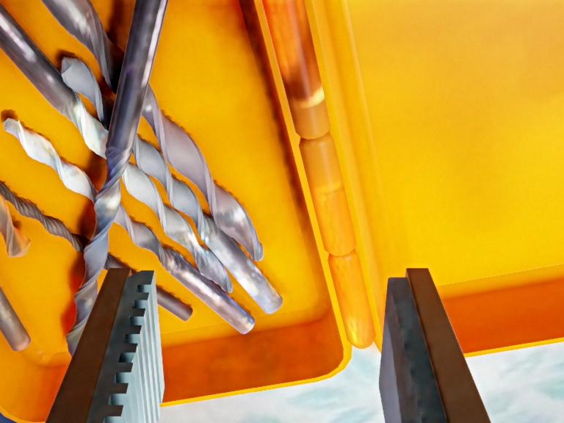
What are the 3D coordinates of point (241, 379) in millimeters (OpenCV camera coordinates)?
(-11, 48, 225)

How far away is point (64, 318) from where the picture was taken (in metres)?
0.234

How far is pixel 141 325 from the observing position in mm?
111

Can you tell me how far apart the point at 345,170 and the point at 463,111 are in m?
0.037

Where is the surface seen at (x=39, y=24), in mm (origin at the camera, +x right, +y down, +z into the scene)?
(-55, -42, 177)

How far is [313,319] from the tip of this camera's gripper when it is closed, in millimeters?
106

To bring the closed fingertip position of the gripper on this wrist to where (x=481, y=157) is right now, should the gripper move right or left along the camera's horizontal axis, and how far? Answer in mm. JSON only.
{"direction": "right", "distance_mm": 53}

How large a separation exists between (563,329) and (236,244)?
9.1 centimetres

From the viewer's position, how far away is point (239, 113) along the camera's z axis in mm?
193

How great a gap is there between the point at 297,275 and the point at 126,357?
4.81 inches

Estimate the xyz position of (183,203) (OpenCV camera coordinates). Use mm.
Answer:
(-25, -2, 203)

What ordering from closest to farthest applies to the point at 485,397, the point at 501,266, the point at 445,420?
the point at 445,420 < the point at 501,266 < the point at 485,397

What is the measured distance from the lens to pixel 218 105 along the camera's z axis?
7.52 inches

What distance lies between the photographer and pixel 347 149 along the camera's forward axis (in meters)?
0.183

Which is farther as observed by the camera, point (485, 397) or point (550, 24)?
point (485, 397)

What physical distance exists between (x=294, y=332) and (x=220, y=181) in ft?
0.181

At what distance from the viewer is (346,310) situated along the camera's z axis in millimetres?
202

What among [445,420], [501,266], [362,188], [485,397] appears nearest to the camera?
[445,420]

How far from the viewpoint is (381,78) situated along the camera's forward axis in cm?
18.8

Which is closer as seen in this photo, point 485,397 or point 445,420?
point 445,420

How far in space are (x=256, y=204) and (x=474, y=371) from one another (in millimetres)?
99

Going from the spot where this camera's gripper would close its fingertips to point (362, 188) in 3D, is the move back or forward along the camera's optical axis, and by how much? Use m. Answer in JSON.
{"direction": "forward", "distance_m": 0.075}

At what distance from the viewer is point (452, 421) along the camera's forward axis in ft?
0.314

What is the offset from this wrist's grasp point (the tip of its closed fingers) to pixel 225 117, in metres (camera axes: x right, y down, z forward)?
(-0.012, -0.043, 0.064)

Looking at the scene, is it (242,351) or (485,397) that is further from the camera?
(485,397)

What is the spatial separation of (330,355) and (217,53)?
0.091 m

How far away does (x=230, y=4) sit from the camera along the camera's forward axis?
176mm
